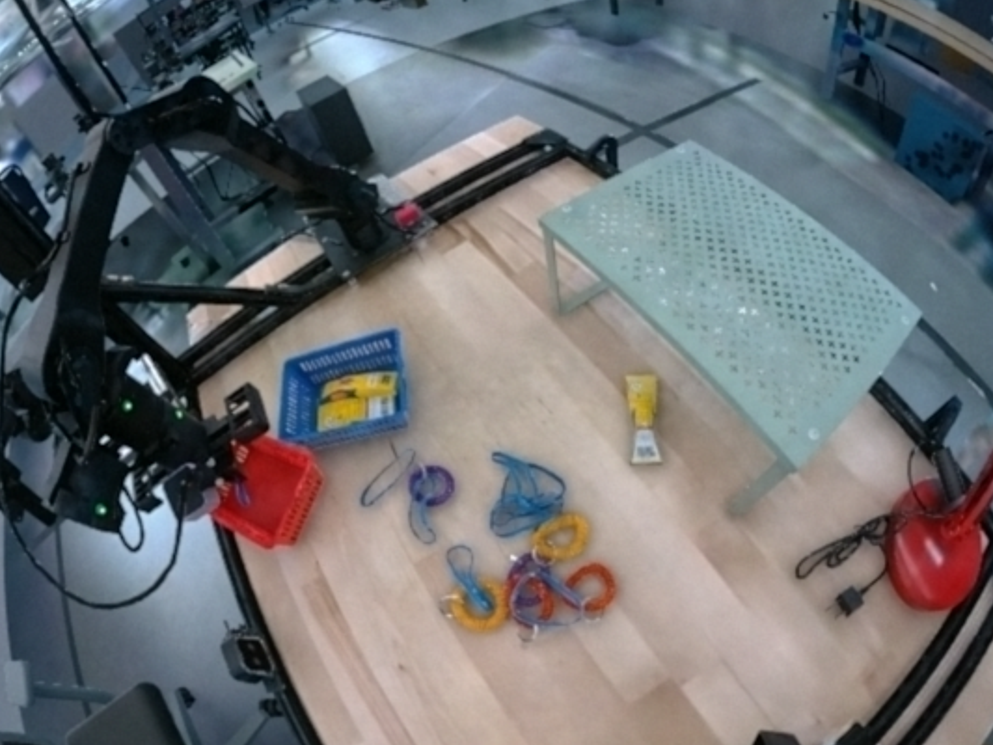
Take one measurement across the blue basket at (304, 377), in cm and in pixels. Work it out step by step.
Physical span ≈ 11.7 cm
Opposite edges: (329, 344), (351, 441)
Span in the image = √((351 - 329)² + (441 - 344)²) = 99 px
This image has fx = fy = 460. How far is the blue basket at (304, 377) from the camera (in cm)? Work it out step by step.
Depth = focal length · physical span / span in the image = 460 · 11.7 / 99 = 54.4 cm
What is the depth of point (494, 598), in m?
0.402
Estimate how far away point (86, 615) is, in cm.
132.0
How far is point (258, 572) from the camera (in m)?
0.461
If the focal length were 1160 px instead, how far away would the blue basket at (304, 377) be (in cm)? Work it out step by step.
Depth = focal length · physical span / span in the image = 1160 · 11.7 / 99 = 137.1 cm
